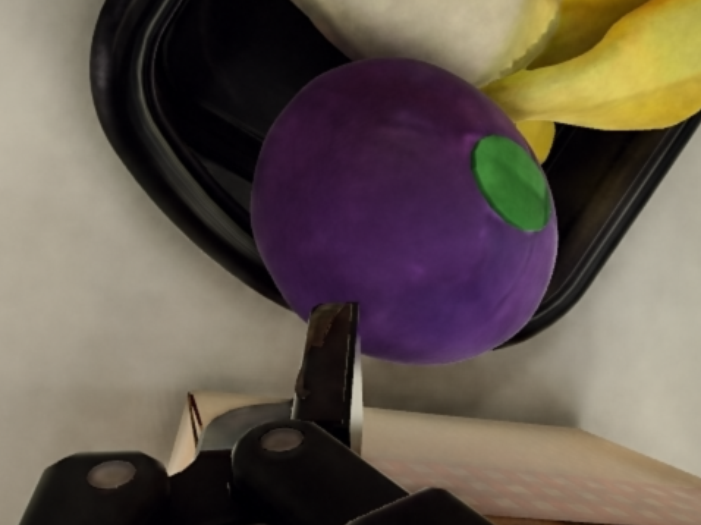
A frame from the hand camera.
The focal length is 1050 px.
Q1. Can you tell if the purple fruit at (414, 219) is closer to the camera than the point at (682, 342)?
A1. yes

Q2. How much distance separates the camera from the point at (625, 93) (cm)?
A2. 23.9 cm

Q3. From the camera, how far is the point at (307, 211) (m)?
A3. 0.212 m

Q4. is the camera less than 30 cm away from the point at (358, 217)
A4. yes

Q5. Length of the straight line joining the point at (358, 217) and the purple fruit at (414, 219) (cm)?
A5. 1.1 cm

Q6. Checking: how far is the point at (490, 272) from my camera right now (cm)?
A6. 21.7 cm

